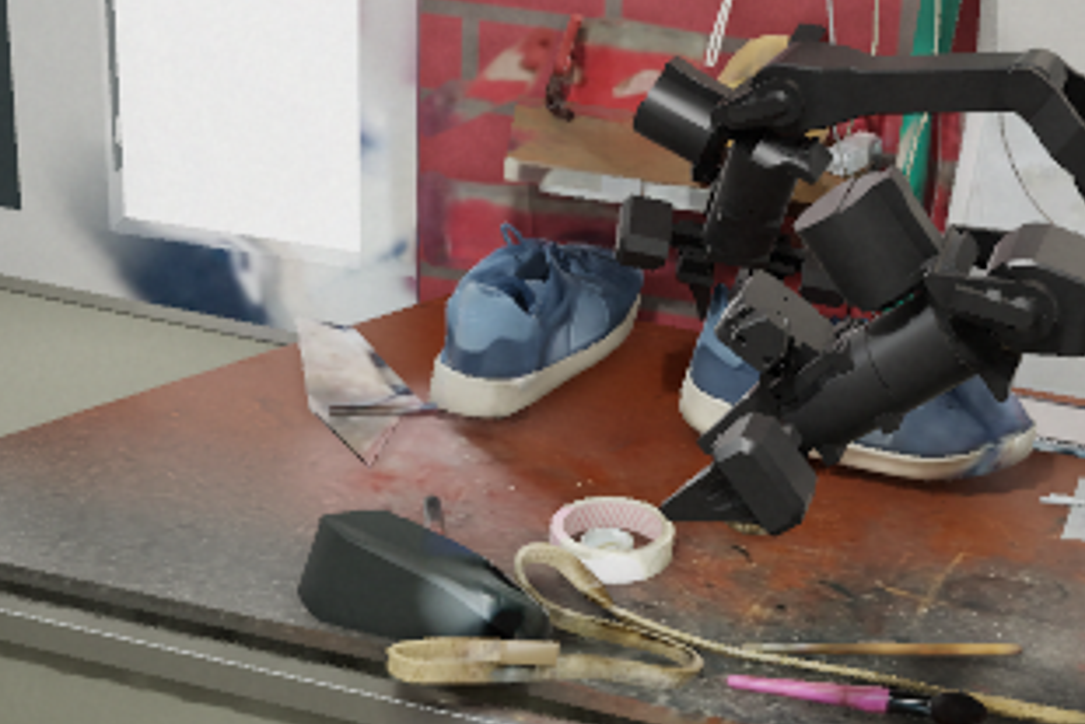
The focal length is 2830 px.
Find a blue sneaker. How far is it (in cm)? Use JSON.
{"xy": [512, 330], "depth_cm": 232.0}
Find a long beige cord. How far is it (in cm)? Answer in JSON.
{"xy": [404, 662], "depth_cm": 199.8}
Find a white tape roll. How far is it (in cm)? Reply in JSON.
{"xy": [631, 568], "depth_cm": 212.6}
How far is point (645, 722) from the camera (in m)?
2.031
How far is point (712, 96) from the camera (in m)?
2.148
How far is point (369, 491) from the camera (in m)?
2.233
